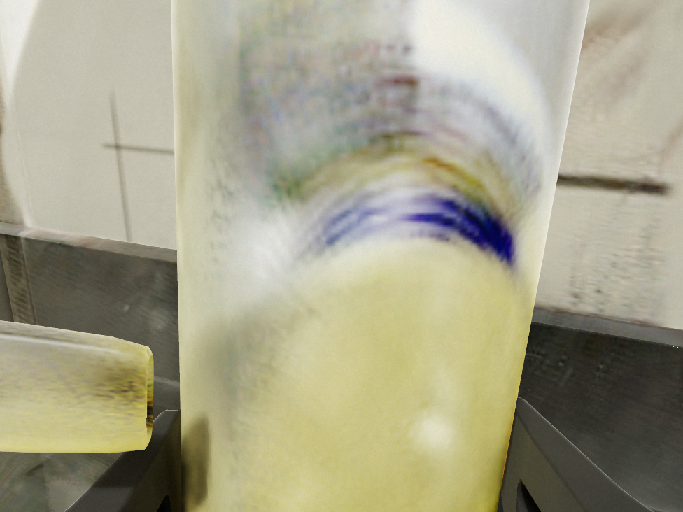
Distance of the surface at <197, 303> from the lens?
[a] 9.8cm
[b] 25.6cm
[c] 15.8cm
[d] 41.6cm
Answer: [a]
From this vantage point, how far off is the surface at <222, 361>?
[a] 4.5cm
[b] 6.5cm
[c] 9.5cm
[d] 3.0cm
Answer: [c]
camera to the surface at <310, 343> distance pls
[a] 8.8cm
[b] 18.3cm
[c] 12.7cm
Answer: [a]
